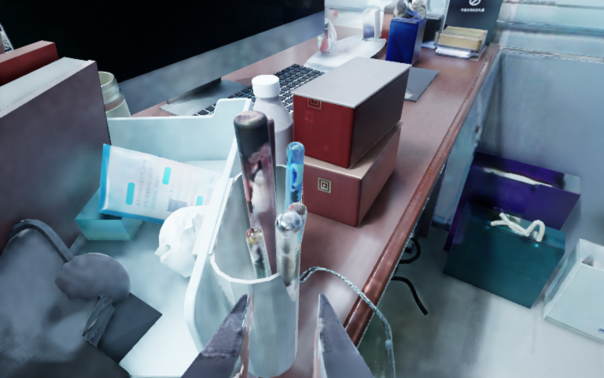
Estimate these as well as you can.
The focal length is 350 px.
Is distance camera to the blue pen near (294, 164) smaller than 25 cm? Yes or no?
Yes

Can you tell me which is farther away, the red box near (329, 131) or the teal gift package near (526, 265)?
The teal gift package

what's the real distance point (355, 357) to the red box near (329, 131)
Approximately 32.3 cm

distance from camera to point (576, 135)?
Approximately 106.9 cm

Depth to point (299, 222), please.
Approximately 12.5 cm

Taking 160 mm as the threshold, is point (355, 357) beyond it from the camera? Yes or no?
No

